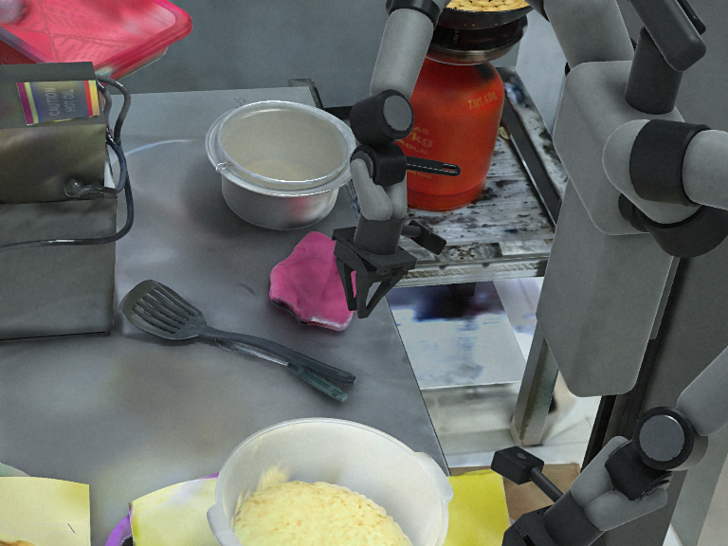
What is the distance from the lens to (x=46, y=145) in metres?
2.196

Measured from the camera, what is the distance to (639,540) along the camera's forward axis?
2576mm

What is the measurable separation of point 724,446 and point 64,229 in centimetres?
137.3

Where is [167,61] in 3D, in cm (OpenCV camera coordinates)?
(-38.7, -41.7, 354.2)

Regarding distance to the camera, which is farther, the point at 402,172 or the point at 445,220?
the point at 445,220

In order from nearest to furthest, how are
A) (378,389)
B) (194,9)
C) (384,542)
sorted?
(384,542)
(378,389)
(194,9)

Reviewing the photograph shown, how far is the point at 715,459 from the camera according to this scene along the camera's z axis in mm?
3187

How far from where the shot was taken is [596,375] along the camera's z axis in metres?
2.265

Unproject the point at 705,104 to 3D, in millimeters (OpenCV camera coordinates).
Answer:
(590, -290, 3107)

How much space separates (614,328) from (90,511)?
678 mm

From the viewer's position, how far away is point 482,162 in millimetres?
3221

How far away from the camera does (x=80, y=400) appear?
232.6 cm

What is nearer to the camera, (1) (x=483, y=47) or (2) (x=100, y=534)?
(2) (x=100, y=534)

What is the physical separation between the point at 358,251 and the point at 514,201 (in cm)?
106.9

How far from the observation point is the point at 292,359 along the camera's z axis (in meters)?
2.396

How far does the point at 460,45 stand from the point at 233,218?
2.109ft

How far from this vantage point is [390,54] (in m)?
2.267
